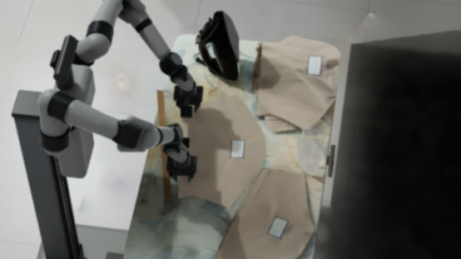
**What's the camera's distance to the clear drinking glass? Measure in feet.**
The camera is separated from the clear drinking glass by 14.5 ft.

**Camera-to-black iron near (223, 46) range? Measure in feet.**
The camera is separated from the black iron near (223, 46) by 14.7 ft.

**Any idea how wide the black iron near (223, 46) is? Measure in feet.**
Edge to edge, the black iron near (223, 46) spans about 0.5 ft.

